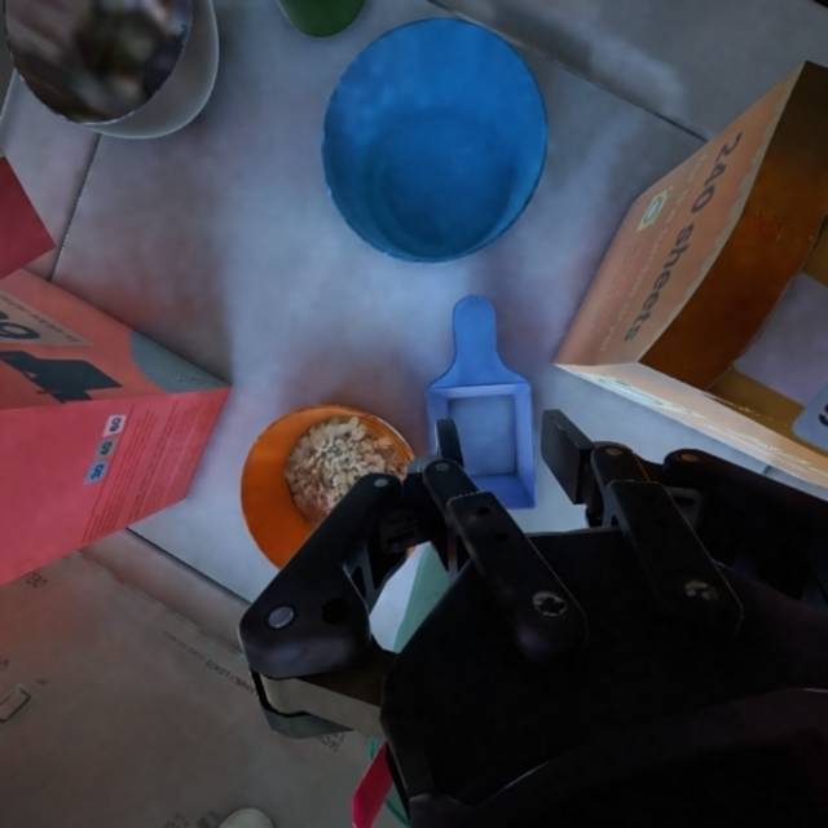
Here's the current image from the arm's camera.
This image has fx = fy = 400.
**What planar move lines the claw up with the spot at pixel column 373, row 458, no forward motion?
[a] left by 59 millimetres / up by 54 millimetres
[b] right by 59 millimetres / down by 54 millimetres
[c] right by 59 millimetres / up by 54 millimetres
[d] left by 59 millimetres / down by 54 millimetres**
[d] left by 59 millimetres / down by 54 millimetres

**Do you need to move left to be aligned with the orange bowl at column 267, row 459?
[a] Yes
[b] No**
[a] Yes

**need to line up on the blue bowl at column 418, row 163, how much each way
[a] left by 28 millimetres / down by 123 millimetres
[b] right by 28 millimetres / up by 123 millimetres
[c] left by 28 millimetres / up by 123 millimetres
[d] right by 28 millimetres / down by 123 millimetres**
[c] left by 28 millimetres / up by 123 millimetres

**The distance from the gripper fingertips to the blue scoop at column 476, row 320 is what?
[a] 131 millimetres
[b] 90 millimetres**
[b] 90 millimetres

